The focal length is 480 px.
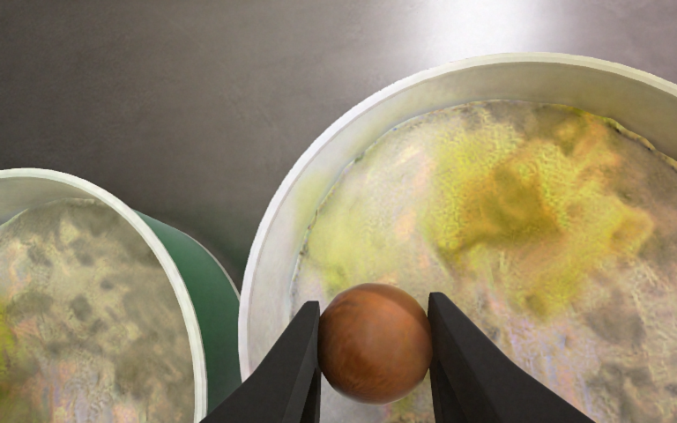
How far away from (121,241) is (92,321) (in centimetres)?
3.5

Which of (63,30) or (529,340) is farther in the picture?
(63,30)

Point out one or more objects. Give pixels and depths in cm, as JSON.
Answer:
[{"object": "brown ball", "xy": [389, 367], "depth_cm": 9.6}, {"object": "food bowl", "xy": [267, 313], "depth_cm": 16.1}]

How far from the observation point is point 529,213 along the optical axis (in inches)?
5.99

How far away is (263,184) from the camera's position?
22.8 cm

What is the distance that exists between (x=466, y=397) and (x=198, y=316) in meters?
0.113

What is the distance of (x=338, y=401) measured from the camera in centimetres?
16.2

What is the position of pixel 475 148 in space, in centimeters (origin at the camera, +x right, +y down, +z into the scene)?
(4.5, -2.1, 15.8)

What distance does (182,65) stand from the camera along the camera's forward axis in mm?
247

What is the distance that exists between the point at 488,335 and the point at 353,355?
2.99 inches

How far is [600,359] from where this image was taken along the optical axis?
5.80 inches

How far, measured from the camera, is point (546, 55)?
0.457ft

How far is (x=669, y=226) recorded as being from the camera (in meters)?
0.145

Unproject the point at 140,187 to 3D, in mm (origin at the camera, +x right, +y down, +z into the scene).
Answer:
(-100, -12, 243)

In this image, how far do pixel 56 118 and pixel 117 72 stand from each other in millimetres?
43

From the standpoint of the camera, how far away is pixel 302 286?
0.566 feet

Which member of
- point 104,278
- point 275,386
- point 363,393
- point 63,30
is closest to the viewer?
point 275,386
